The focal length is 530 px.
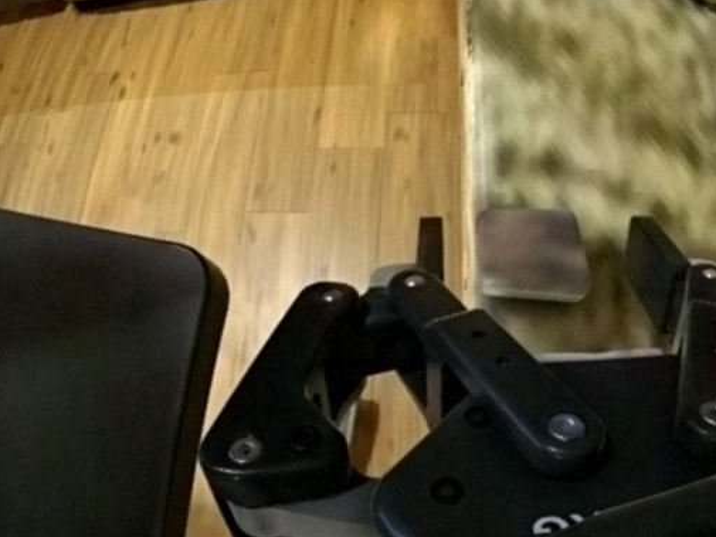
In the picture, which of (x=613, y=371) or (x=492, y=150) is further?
(x=492, y=150)

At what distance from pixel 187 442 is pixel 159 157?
3.946 ft

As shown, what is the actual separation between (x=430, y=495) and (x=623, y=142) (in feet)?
0.551

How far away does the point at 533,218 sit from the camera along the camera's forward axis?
0.550ft

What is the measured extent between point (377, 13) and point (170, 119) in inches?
23.52

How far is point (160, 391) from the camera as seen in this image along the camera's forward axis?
164mm

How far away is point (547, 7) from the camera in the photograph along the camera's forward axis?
20.9cm

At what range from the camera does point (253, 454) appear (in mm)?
79

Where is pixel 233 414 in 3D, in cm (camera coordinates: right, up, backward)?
(-2.2, -2.5, -8.8)

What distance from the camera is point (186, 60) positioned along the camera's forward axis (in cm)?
132.1

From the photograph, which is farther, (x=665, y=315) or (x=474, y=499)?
(x=665, y=315)

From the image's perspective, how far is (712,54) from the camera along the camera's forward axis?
191 millimetres

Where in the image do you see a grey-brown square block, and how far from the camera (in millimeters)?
(504, 254), 166 millimeters

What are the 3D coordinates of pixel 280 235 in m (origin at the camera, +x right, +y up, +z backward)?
(-0.167, 0.068, -1.131)

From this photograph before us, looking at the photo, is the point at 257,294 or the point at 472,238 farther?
the point at 257,294

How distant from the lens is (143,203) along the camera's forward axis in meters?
1.210

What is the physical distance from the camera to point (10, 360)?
176 millimetres

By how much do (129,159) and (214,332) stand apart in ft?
4.053
